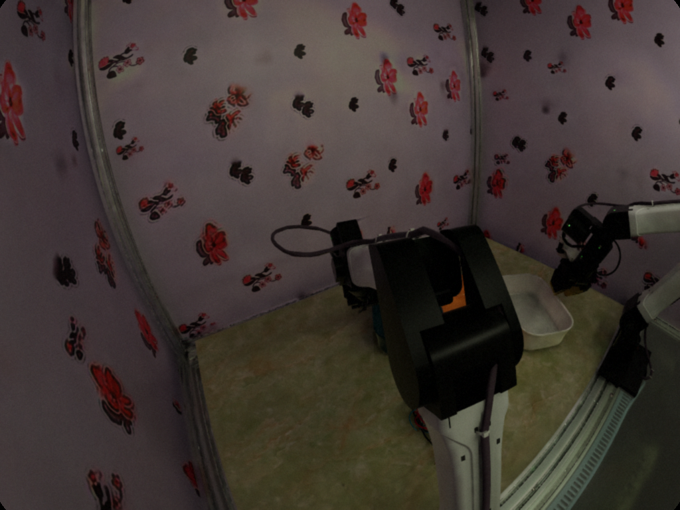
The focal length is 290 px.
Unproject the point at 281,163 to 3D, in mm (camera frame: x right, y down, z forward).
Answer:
(-152, -238, 714)

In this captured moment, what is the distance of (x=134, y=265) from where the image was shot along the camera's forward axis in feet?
1.848

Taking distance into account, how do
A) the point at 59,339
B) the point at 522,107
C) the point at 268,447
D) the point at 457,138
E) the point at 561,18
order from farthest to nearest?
the point at 457,138
the point at 522,107
the point at 561,18
the point at 268,447
the point at 59,339

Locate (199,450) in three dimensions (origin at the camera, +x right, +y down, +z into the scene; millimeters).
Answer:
(-301, 419, 471)

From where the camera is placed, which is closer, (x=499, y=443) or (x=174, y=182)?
(x=499, y=443)

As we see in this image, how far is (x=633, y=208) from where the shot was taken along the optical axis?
1.185ft

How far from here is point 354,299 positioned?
58.3cm

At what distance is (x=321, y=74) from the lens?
0.665 m

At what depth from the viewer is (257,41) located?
1.821 feet

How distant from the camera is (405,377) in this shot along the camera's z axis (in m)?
0.187

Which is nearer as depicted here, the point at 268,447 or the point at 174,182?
the point at 268,447

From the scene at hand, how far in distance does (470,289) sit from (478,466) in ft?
0.485

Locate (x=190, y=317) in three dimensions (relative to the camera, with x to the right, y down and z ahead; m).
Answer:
(-0.426, 0.178, 0.736)

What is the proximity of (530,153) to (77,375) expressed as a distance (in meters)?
1.277

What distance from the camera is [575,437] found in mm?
348

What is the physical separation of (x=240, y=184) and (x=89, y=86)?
452 millimetres

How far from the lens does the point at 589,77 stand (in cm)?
52.3

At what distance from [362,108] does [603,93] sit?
0.764 meters

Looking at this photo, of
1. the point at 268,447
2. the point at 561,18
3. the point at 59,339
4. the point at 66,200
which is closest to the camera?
the point at 59,339

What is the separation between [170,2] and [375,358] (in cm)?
97.5

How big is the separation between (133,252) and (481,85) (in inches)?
49.02

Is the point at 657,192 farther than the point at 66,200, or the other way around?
the point at 657,192

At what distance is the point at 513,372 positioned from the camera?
172 mm
